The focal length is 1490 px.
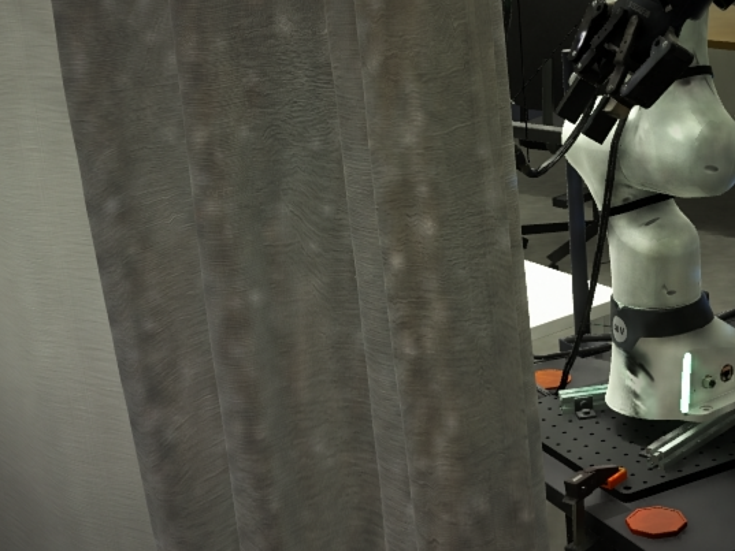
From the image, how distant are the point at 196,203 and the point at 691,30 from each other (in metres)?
0.66

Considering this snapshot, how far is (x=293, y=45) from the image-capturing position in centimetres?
139.8

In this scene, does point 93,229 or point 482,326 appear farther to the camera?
point 93,229

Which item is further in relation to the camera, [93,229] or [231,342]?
[93,229]

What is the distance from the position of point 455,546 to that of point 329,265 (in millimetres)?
321

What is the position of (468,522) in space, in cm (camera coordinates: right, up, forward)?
(8.8, -21.5, 129.1)

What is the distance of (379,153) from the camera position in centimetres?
120.8

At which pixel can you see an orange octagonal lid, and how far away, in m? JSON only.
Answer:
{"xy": [650, 524], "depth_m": 1.685}

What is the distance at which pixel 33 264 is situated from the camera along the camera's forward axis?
6.774ft

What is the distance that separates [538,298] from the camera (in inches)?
105.65

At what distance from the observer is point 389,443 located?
55.70 inches

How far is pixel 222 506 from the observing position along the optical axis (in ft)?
5.60

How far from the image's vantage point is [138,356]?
163.4 cm

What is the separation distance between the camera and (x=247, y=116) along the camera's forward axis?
4.631 ft

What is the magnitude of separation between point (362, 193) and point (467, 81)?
175 millimetres

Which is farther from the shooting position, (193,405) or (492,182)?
(193,405)

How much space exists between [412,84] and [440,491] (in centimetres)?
35.8

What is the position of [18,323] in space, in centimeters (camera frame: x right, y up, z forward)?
(-50.3, -6.9, 215.4)
